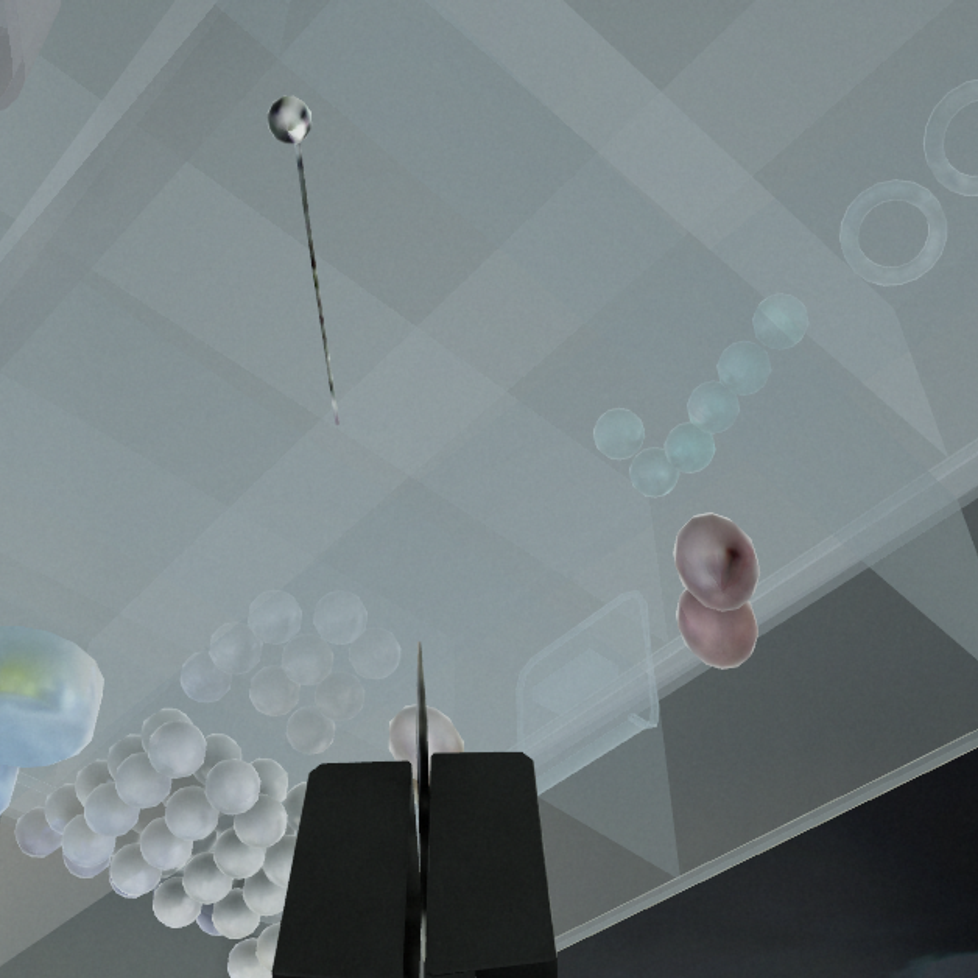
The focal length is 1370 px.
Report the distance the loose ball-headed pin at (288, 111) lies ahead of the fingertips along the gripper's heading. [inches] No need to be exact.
2 in

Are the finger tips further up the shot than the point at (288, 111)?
No

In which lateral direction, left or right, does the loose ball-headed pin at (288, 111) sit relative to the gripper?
Left

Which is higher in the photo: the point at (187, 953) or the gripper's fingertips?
The gripper's fingertips

